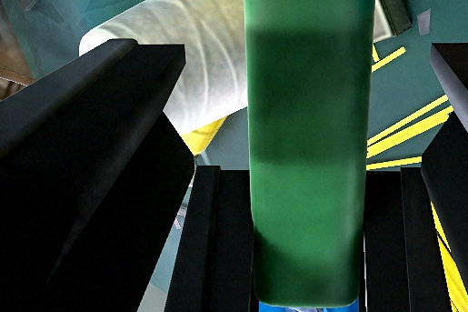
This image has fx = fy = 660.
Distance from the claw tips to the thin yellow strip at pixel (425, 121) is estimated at 421 mm.
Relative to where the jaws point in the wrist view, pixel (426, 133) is 142 mm down.
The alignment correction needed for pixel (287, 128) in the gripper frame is 3 mm left and 5 mm down.
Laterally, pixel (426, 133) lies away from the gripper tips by 94 mm right.
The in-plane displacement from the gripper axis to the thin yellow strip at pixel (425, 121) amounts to 91 mm right and 130 mm down.
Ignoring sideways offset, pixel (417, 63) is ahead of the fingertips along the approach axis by 389 mm.
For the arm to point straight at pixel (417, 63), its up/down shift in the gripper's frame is 85 mm down.
